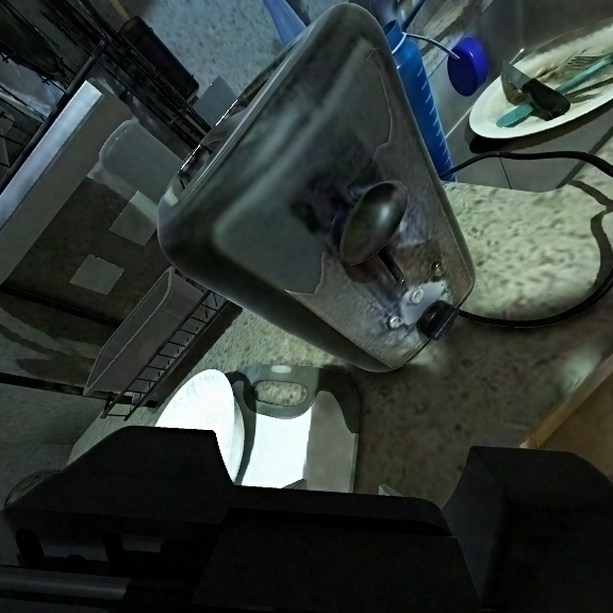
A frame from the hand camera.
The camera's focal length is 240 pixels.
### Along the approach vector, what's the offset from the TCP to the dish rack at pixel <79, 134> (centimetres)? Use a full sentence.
The gripper's remaining advance to be level with the dish rack at pixel <79, 134> is 16.9 centimetres.

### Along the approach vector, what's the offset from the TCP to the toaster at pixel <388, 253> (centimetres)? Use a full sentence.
The gripper's remaining advance to be level with the toaster at pixel <388, 253> is 2.5 centimetres.

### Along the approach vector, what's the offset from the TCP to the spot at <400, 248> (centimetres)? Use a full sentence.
The gripper's remaining advance to be level with the spot at <400, 248> is 2.8 centimetres.

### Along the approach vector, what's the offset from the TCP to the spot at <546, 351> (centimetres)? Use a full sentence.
The gripper's remaining advance to be level with the spot at <546, 351> is 5.1 centimetres.

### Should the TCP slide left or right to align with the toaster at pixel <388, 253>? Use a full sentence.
Relative to the gripper, the toaster at pixel <388, 253> is on the right.

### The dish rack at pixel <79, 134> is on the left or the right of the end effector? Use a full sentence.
In the photo, the dish rack at pixel <79, 134> is found to the left of the gripper.

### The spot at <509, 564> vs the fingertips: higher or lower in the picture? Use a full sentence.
The spot at <509, 564> is lower in the picture.

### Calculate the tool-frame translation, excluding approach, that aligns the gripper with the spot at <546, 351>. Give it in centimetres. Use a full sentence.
The alignment correction needed for the spot at <546, 351> in gripper coordinates is 13.4 centimetres right and 6.2 centimetres up.

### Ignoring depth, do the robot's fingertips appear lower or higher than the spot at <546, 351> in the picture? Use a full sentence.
In the picture, the robot's fingertips appear lower than the spot at <546, 351>.

